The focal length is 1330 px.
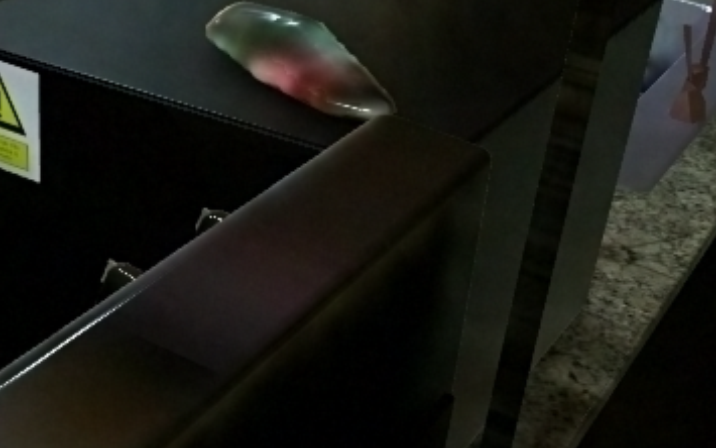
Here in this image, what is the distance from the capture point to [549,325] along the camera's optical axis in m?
1.066

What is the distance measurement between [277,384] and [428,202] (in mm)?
124

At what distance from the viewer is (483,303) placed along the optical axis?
86.4 centimetres

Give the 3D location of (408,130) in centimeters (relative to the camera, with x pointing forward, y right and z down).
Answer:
(59.6, 2.2, -4.2)

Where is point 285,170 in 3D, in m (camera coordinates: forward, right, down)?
(0.722, -0.039, -0.029)

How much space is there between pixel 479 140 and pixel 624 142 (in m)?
0.369

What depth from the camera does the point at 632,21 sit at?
0.966 metres

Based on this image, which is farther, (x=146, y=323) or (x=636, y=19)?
(x=636, y=19)

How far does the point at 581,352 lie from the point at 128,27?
1.588ft

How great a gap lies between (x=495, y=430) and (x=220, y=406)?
0.308 m

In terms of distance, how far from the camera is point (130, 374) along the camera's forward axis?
0.405m

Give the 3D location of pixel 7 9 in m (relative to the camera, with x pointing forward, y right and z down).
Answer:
(0.842, -0.222, -0.136)

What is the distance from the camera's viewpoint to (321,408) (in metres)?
0.498

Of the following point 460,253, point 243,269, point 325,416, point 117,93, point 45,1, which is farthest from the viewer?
point 45,1

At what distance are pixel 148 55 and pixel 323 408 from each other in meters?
0.360

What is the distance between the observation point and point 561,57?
872 millimetres

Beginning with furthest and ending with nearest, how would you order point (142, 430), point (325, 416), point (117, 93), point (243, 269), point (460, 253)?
point (117, 93) → point (460, 253) → point (325, 416) → point (243, 269) → point (142, 430)

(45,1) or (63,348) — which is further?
(45,1)

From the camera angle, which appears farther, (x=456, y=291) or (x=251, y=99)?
(x=251, y=99)

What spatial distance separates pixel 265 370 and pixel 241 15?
404mm

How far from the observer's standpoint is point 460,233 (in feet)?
1.927

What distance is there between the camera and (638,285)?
4.004 ft

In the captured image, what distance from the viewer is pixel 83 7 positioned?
0.861 m
